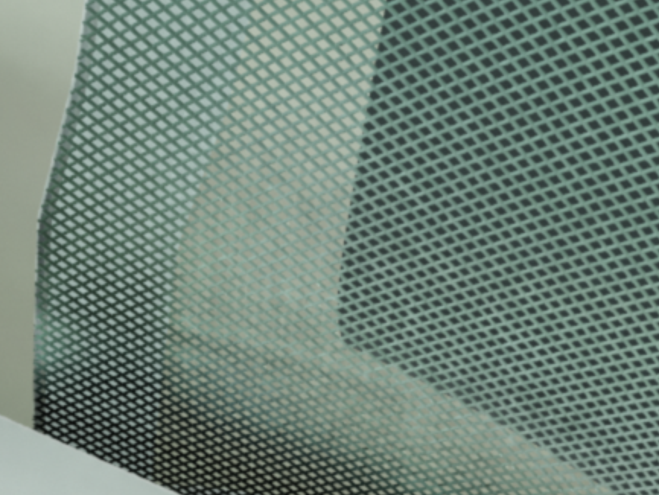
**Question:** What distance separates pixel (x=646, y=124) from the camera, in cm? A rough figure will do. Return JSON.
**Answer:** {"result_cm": 61}

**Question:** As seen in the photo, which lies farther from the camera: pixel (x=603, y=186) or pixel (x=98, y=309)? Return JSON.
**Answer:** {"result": "pixel (x=98, y=309)"}

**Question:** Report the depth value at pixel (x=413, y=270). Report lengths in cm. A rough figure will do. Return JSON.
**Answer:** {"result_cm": 58}

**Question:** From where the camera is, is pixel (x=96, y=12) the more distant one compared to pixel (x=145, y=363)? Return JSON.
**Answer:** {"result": false}

